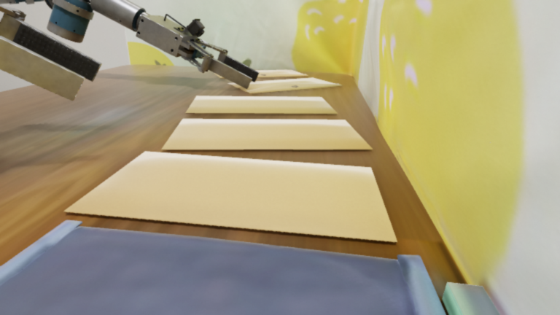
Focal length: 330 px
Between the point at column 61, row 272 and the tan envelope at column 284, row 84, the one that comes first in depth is the point at column 61, row 272.
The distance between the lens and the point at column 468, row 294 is 5.6 inches.
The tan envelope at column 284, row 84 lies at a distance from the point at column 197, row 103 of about 8.4 inches.
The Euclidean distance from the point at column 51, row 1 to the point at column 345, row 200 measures 29.6 inches.
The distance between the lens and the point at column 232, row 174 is 10.6 inches.
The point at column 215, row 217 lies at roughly 8.2 inches from the camera.
